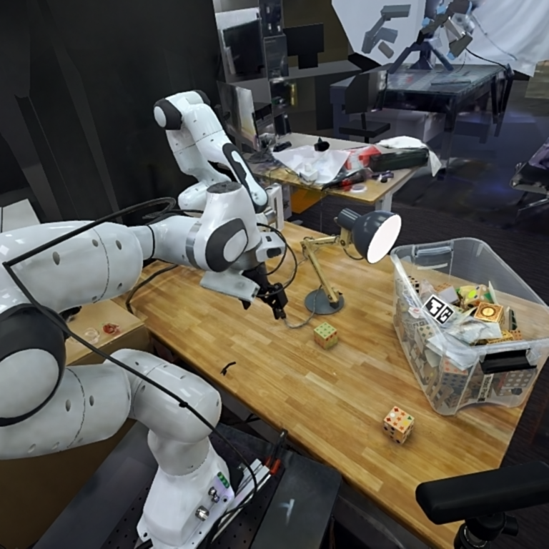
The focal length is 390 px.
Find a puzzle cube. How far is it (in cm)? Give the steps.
Position in the image: (321, 336)
Opposite edges: (319, 326), (332, 345)
Apparent size = sqrt((332 - 319)^2 + (345 - 326)^2) = 23 px
True size ≈ 7.6 cm
Depth = focal length * true size / apparent size = 390 * 7.6 / 23 = 128.9 cm
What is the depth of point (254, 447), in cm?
102.4
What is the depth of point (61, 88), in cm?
193.5
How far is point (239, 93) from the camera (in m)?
2.207
